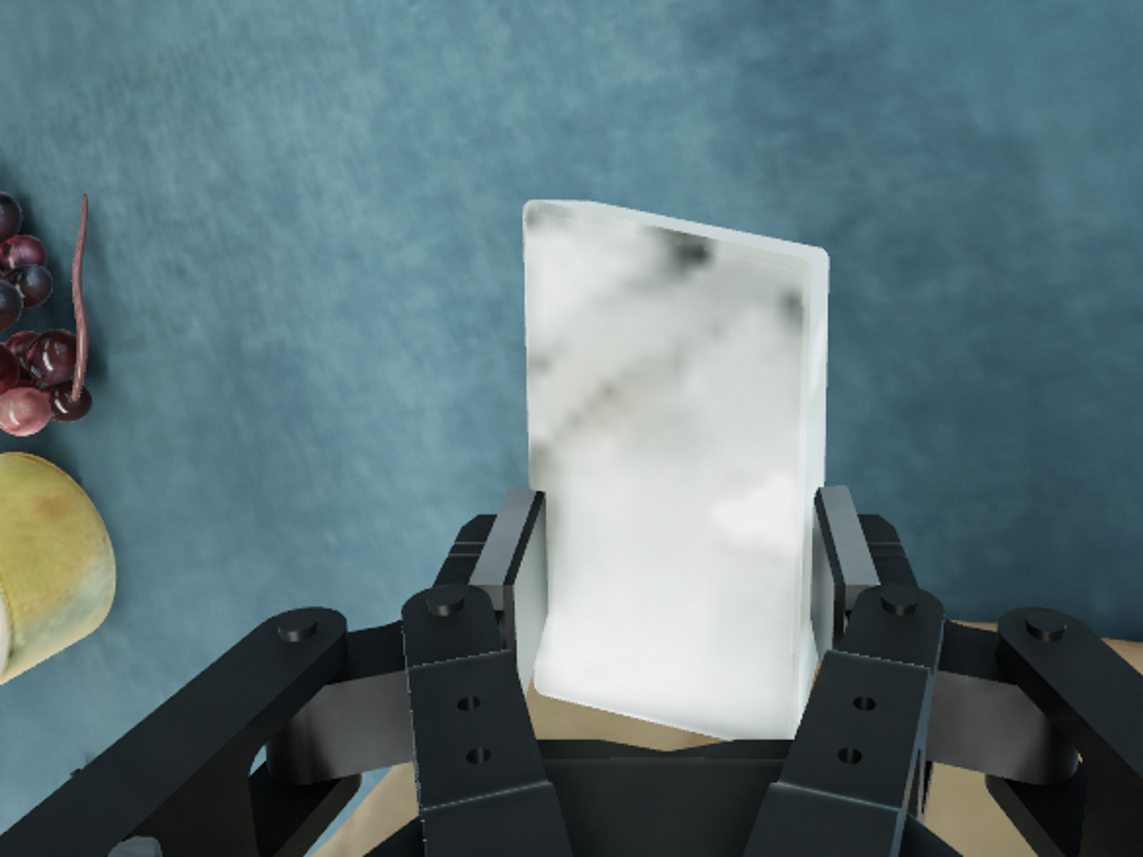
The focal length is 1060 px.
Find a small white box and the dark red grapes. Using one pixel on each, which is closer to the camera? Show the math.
Small white box: at (639, 478), depth ≈ 17.6 cm
Dark red grapes: at (10, 382), depth ≈ 41.8 cm
Compare the depths: 17.6 < 41.8
Closer: small white box
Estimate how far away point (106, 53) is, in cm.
41.3
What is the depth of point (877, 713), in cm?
11.4
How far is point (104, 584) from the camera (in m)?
0.46
